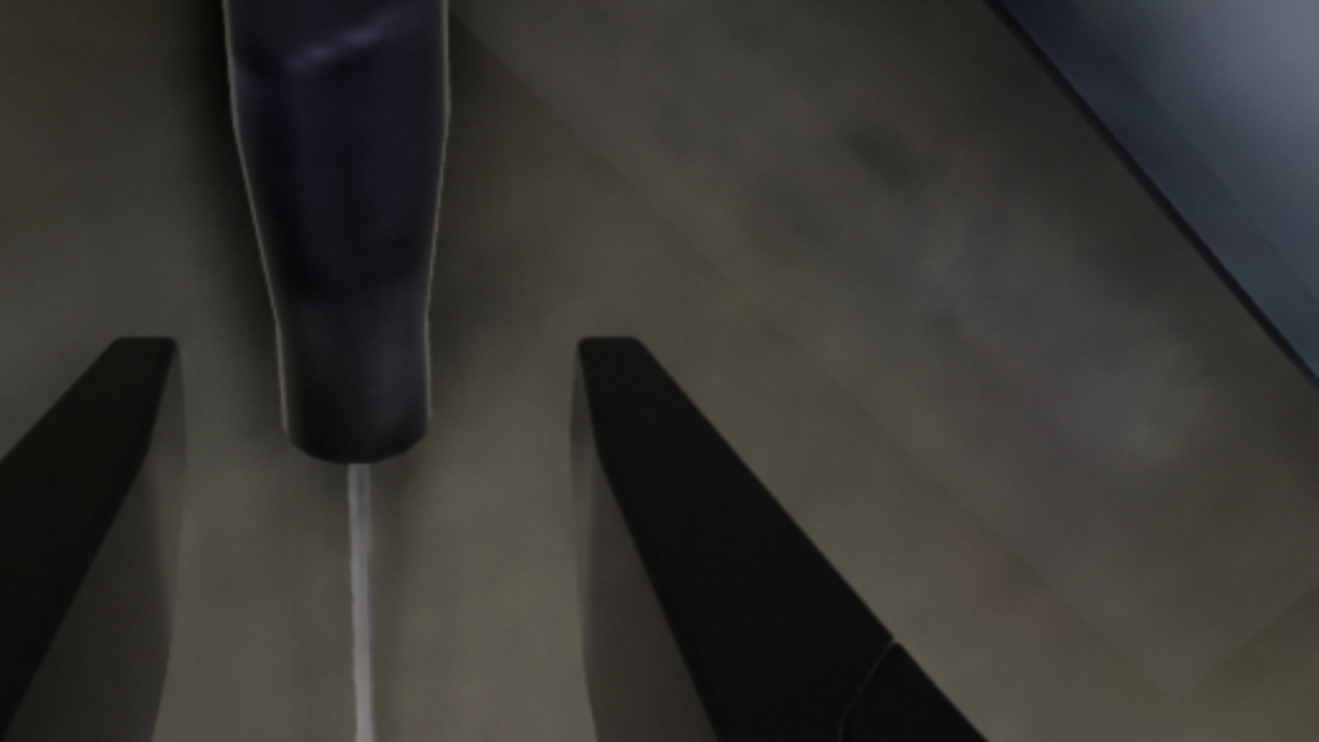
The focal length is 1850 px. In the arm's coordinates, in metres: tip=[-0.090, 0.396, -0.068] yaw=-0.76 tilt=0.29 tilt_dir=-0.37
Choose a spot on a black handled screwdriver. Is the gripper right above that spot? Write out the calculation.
Black handled screwdriver: pixel (345, 130)
Where the gripper would land: (336, 302)
Error right in the picture ≈ 0.000 m
Error up in the picture ≈ 0.014 m
Picture right, in the arm's axes = (cos(yaw), sin(yaw)) = (cos(-0.76), sin(-0.76)) = (0.725, -0.689)
Picture up, in the arm's axes = (-sin(yaw), cos(yaw)) = (0.689, 0.725)
Move = error right × picture right + error up × picture up = 0.000 × (0.725, -0.689) + 0.014 × (0.689, 0.725) = (0.010, 0.010) m
New position = tip + move = (-0.090, 0.396) + (0.010, 0.010) = (-0.080, 0.406) m
Distance to move = √(0.010² + 0.010²) = 0.014 m
Lined up (within 0.02 m)? 0.014 < 0.02, so yes
